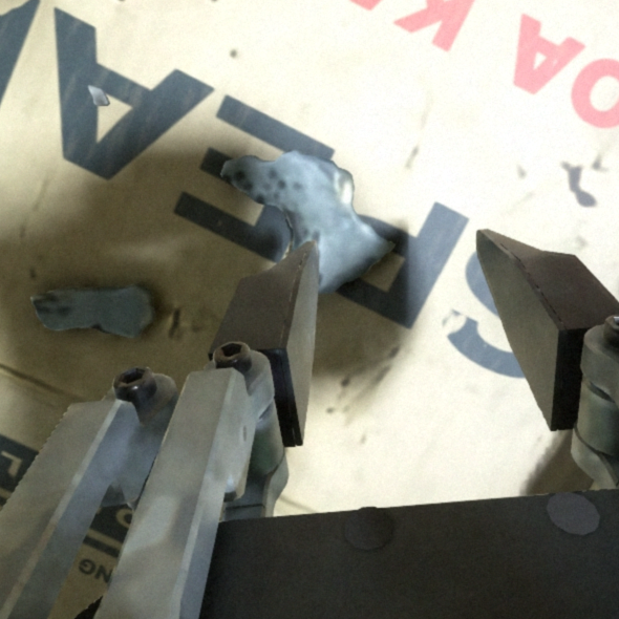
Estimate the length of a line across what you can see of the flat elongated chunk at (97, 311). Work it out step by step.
True size ≈ 4.0 cm
Opposite edges: (36, 315), (154, 309)
Apparent size = sqrt((154 - 36)^2 + (315 - 309)^2) = 118 px
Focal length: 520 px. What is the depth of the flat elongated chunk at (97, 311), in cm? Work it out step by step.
Depth = focal length * true size / apparent size = 520 * 4.0 / 118 = 17.6 cm
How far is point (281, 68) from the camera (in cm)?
18.3
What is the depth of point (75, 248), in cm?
19.3
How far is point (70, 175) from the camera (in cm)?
19.0
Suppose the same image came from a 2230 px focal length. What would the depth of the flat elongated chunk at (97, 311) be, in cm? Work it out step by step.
Depth = focal length * true size / apparent size = 2230 * 4.0 / 118 = 75.6 cm
